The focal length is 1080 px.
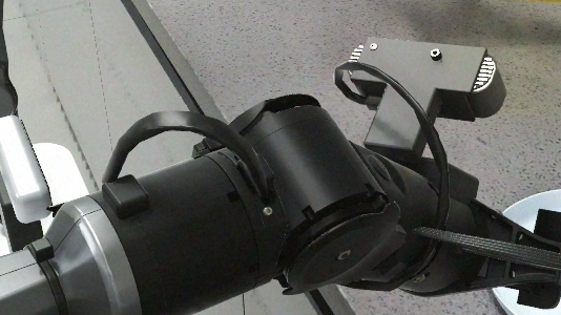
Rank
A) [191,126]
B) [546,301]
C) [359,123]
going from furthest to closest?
[359,123] → [546,301] → [191,126]

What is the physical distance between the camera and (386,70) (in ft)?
1.80

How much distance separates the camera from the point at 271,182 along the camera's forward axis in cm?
40.7

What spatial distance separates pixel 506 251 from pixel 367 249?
0.237 ft

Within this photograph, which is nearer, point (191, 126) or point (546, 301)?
point (191, 126)

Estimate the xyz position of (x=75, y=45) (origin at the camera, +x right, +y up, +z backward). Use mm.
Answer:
(-348, 190, -1840)

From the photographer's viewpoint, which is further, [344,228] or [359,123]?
[359,123]

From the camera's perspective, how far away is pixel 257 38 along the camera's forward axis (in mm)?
1056

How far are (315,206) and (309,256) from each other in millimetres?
20

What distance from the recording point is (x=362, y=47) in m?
0.56

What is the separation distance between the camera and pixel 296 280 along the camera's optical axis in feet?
1.40

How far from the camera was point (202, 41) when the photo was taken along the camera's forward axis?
1.05 meters

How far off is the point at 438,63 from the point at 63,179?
1.976 ft

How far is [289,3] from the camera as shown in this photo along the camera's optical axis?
1106 mm

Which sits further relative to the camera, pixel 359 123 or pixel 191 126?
pixel 359 123

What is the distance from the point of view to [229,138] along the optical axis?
380 millimetres

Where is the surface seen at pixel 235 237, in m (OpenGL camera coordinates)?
(-0.016, -0.030, -0.401)

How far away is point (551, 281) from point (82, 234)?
251 millimetres

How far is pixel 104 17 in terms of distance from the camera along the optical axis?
4.923 feet

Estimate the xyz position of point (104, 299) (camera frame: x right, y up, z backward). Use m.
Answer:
(-0.062, -0.050, -0.382)

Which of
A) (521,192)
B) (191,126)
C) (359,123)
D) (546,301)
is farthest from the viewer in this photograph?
(359,123)

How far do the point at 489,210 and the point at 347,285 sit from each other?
10.8 cm

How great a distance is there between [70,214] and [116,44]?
1.10m
